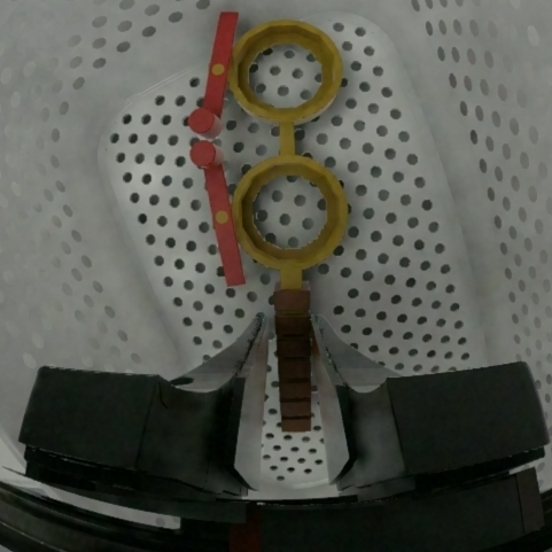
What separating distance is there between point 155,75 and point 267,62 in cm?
5.4

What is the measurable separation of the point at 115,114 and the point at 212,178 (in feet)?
0.23

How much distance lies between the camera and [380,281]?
15.6 centimetres

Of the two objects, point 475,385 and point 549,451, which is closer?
point 475,385

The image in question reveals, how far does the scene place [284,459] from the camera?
0.639ft

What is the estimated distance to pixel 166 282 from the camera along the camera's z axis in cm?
16.7

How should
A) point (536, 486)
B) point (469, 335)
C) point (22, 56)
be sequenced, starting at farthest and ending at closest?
1. point (469, 335)
2. point (22, 56)
3. point (536, 486)

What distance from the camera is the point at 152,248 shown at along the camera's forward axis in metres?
0.16

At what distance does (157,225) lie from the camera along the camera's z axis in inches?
6.06

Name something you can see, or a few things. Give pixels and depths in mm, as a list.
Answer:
- lorgnette (295, 297): 136 mm

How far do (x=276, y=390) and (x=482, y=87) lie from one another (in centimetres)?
20.1

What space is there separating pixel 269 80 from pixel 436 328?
0.15 metres

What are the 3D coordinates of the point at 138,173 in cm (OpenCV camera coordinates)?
(-6.8, -5.0, 14.8)

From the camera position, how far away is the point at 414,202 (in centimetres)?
14.6

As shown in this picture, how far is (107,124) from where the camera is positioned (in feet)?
0.46

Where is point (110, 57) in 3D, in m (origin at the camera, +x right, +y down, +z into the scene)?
(-0.074, -0.095, 0.112)

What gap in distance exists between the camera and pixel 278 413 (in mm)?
178

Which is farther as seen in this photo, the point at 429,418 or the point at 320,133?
the point at 320,133
